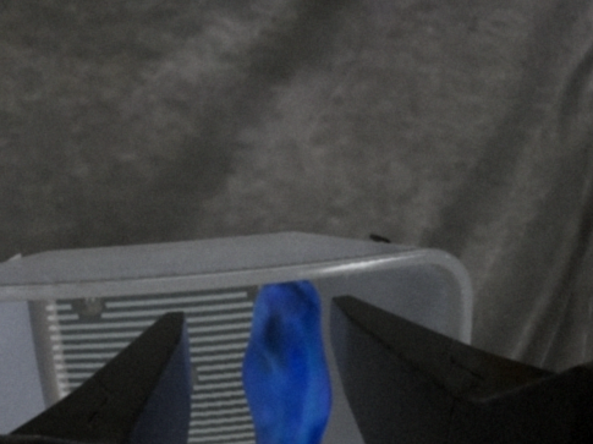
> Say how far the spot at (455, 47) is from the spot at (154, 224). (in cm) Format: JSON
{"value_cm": 10.9}
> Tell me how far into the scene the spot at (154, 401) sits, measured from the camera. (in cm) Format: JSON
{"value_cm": 7.0}
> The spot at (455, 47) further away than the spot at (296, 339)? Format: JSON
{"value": true}
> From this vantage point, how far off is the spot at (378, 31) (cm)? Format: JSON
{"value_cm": 15.4}
